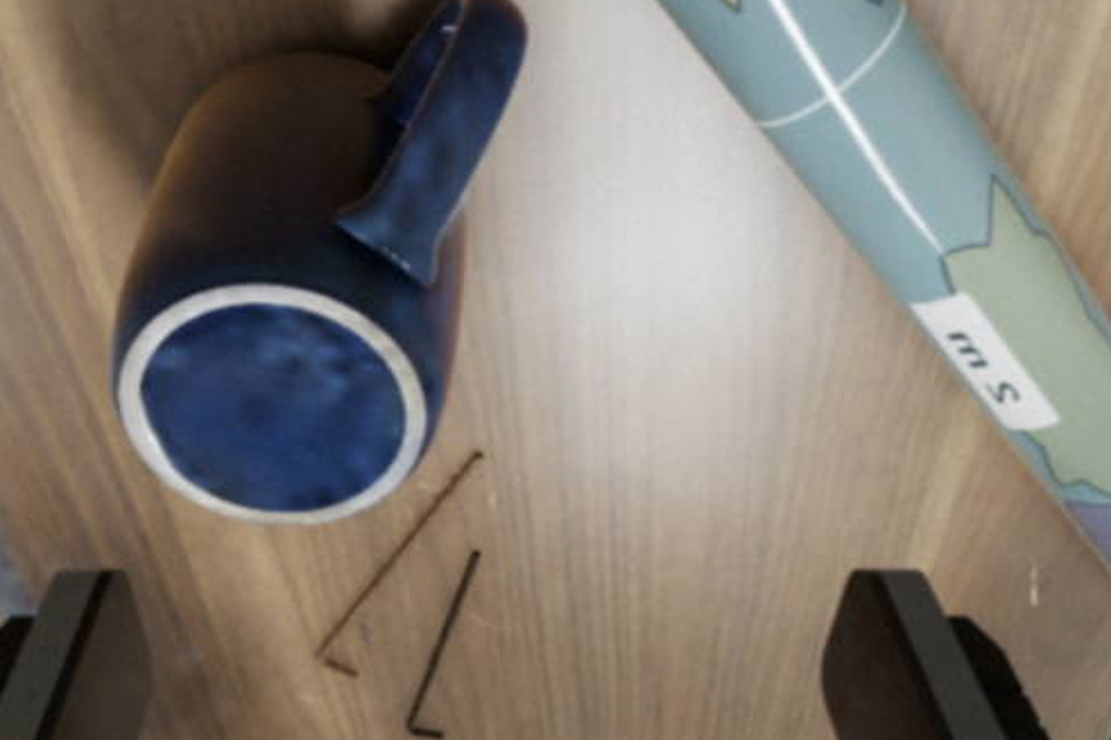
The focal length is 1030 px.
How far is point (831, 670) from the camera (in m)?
0.127
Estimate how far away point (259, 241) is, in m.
0.200
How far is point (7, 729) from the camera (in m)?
0.100
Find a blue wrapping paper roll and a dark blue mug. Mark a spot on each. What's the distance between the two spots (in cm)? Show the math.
Blue wrapping paper roll: at (928, 216), depth ~ 26.1 cm
Dark blue mug: at (324, 200), depth ~ 21.3 cm
Difference across the image ~ 14.7 cm
Depth difference = 26.1 - 21.3 = 4.8 cm
Distance = sqrt(difference across the image**2 + depth difference**2) = sqrt(14.7**2 + 4.8**2) = 15.5 cm
